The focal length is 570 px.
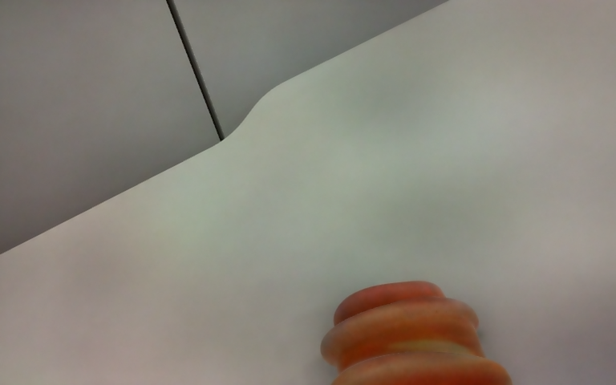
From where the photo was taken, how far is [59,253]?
1.040 feet

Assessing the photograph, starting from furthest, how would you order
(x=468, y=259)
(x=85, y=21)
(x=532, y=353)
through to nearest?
(x=85, y=21) > (x=468, y=259) > (x=532, y=353)

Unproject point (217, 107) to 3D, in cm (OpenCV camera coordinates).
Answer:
(-5.9, -5.5, 37.4)

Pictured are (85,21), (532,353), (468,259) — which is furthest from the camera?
(85,21)

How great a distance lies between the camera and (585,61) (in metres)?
0.350

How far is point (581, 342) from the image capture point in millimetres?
238

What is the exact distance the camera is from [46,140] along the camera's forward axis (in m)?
0.326

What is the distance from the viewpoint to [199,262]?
0.976 ft

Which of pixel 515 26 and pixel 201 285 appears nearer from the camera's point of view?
pixel 201 285

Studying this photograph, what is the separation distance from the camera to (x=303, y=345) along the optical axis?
25.8 cm

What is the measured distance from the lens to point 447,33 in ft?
1.282

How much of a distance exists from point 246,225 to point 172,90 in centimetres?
10.3

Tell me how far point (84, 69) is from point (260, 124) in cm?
10.7

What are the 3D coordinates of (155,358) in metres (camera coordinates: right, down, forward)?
(-0.071, 0.077, 0.266)

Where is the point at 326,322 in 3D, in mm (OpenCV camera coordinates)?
(8, 60, 263)

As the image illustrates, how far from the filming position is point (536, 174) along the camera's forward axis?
0.300m

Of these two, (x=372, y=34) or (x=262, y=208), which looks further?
(x=372, y=34)

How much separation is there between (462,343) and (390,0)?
0.260 meters

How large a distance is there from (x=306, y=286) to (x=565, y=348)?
0.382ft

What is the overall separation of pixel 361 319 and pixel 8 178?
232 mm

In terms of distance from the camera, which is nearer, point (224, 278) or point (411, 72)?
point (224, 278)

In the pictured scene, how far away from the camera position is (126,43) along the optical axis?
31.6cm
